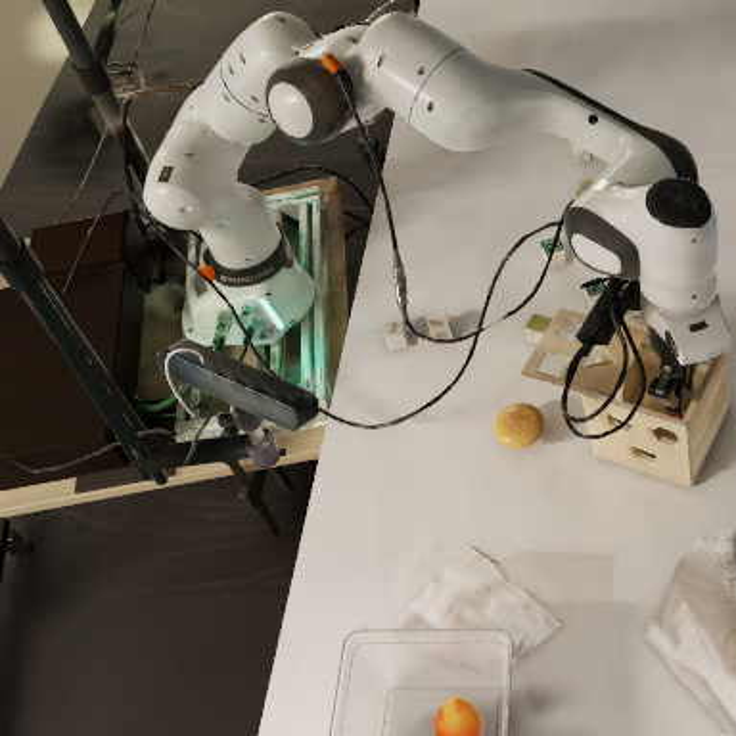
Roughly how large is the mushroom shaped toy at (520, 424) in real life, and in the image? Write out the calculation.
True span ≈ 7.1 cm
Opposite edges: (494, 434), (543, 417)
Apparent span = √((543 - 494)² + (434 - 417)²) = 52 px
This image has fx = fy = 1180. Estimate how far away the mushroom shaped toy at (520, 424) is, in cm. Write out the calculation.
Distance from the camera = focal length × true span / apparent span = 1180 × 7.1 / 52 = 161.1 cm
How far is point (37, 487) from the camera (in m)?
1.85
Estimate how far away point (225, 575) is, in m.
2.84
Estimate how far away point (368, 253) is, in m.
1.92
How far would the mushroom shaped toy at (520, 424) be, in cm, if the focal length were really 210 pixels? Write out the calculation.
Distance from the camera = focal length × true span / apparent span = 210 × 7.1 / 52 = 28.7 cm
